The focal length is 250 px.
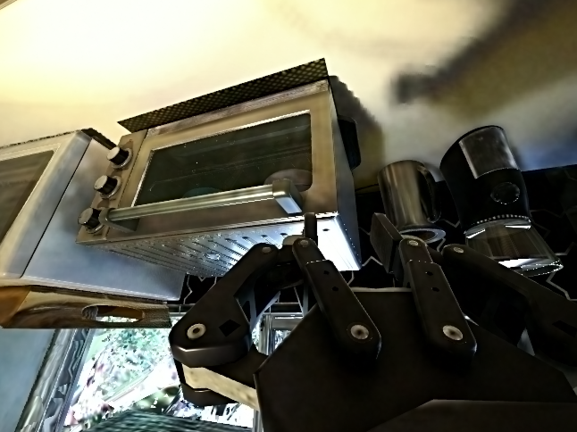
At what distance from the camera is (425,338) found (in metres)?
0.073

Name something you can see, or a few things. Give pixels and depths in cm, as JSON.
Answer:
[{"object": "metallic cylindrical container", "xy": [405, 207], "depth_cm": 54.6}, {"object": "wooden tray", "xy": [7, 299], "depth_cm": 44.9}, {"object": "coffee grinder", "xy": [490, 220], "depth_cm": 46.7}, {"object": "grey toaster oven", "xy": [247, 197], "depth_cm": 26.4}]

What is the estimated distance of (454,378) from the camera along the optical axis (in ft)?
0.212

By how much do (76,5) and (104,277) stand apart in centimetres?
46.4

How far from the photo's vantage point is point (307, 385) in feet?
0.212

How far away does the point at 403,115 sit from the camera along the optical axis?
1.492 feet

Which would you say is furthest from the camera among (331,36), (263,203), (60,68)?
(60,68)

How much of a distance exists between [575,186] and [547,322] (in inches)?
30.66

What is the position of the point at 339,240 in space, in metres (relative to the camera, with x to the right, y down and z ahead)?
(0.073, 0.033, 0.349)

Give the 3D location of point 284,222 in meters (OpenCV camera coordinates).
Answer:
(-0.004, 0.007, 0.298)

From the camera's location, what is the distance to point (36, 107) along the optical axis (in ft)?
1.551

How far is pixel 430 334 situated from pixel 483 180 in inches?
20.11

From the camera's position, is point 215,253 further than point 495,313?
Yes

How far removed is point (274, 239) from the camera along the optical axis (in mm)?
353

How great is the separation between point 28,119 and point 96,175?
170 mm

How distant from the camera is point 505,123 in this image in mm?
463

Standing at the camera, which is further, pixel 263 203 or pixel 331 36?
pixel 331 36

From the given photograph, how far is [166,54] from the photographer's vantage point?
0.363m
